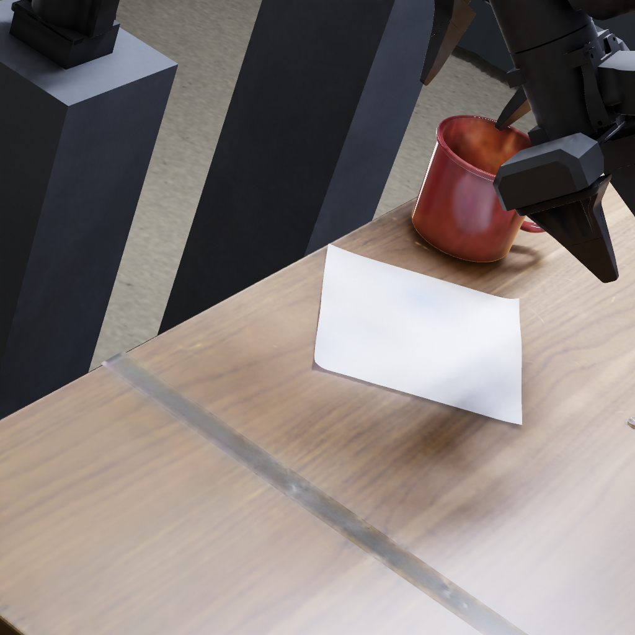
Going straight from the point at x=238, y=497 to the white paper towel at x=368, y=312 covers 0.25 m.
The white paper towel at x=368, y=312 sits 1.36 m from the camera.
The depth at the point at x=528, y=156 is 1.19 m.
The direct distance between the point at x=160, y=446 and the point at x=528, y=156 works out to 0.29 m.
Looking through the camera, the point at x=315, y=500 is about 1.18 m away.
The image puts the point at x=143, y=157 at a depth of 1.62 m.
